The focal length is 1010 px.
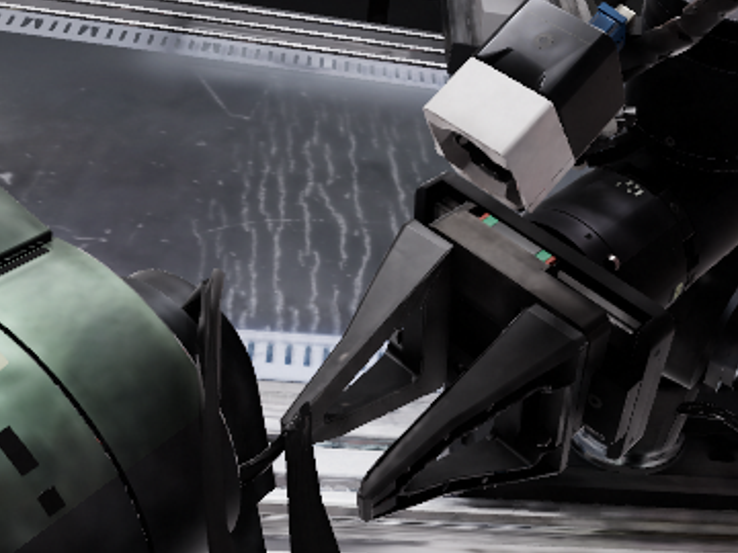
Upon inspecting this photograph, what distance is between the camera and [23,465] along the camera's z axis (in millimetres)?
123

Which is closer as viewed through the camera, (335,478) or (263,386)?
(335,478)

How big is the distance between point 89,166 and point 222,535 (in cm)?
64.8

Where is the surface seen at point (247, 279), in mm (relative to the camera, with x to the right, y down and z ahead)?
(-76, 2, 661)

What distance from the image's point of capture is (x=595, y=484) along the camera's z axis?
0.528 meters

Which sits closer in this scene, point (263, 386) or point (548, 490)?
point (548, 490)

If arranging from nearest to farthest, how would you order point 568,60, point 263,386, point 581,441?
1. point 568,60
2. point 581,441
3. point 263,386

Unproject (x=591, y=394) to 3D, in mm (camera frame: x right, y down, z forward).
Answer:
(71, 38, 317)

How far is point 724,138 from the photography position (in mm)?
328

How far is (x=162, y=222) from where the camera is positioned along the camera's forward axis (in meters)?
0.699

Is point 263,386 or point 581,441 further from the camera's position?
point 263,386

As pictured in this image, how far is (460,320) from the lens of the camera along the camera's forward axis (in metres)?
0.354

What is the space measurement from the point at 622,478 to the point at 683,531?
0.052m

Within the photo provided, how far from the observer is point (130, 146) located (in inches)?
30.19

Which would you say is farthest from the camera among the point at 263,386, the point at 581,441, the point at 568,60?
the point at 263,386

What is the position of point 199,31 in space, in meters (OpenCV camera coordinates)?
(-0.146, -0.216, 0.934)

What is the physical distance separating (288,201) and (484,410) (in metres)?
0.458

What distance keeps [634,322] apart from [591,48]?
91 millimetres

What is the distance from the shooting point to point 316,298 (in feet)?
2.144

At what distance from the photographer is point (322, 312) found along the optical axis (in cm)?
64.3

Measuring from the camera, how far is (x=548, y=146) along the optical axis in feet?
0.854

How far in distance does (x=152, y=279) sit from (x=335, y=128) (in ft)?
2.207

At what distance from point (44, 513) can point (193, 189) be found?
2.039 ft
